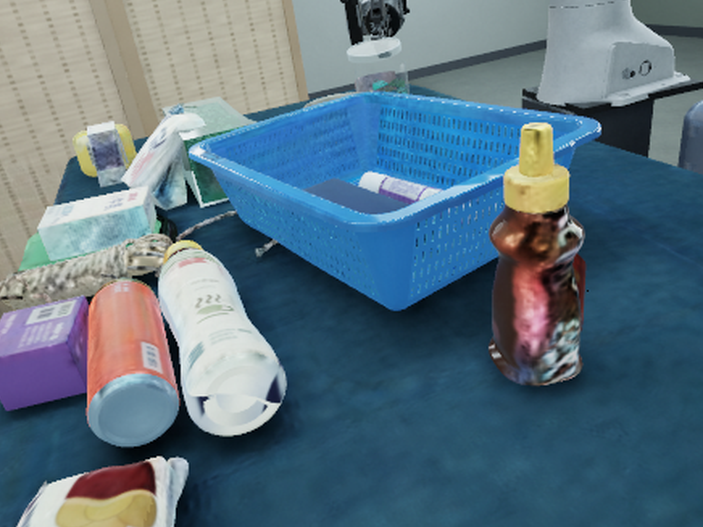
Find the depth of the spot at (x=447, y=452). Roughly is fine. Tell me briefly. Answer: Roughly 33 cm.
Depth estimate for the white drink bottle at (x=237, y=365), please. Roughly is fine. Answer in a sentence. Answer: Its depth is about 34 cm.
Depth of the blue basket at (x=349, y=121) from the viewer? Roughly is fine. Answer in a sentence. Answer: The blue basket at (x=349, y=121) sits about 72 cm away.
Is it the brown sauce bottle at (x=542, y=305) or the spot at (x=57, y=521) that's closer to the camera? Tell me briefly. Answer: The spot at (x=57, y=521).
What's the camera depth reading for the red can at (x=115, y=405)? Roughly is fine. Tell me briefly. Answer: Roughly 35 cm.
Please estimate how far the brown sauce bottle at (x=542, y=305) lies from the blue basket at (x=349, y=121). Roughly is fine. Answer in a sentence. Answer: I'd say 44 cm.
